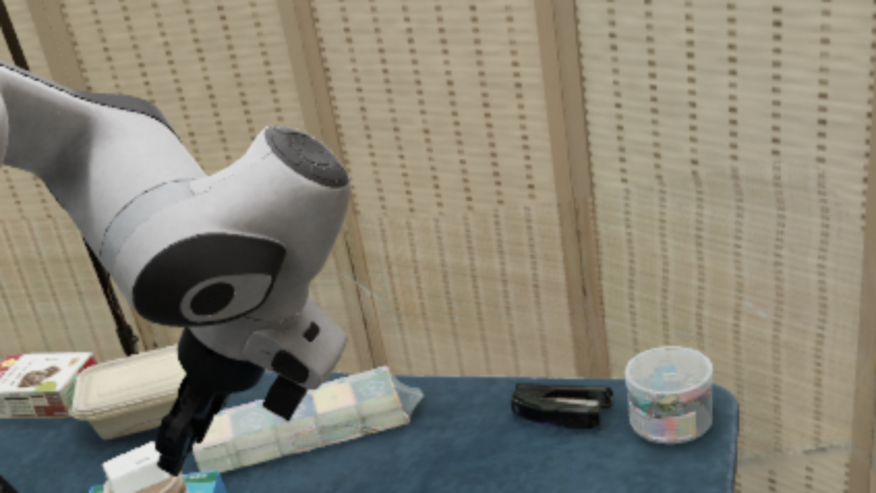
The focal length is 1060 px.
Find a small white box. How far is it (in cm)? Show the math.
Position in the image: (129, 473)
Edge pixels: (127, 452), (143, 488)
Span in pixels = √((143 − 127)² + (488 − 452)²) = 39 px
True span ≈ 4.3 cm
Distance = focal length × true span ÷ span in pixels = 1060 × 4.3 ÷ 39 = 116.9 cm
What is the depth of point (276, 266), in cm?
74.1
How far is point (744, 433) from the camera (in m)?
1.641
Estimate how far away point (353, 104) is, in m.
1.789
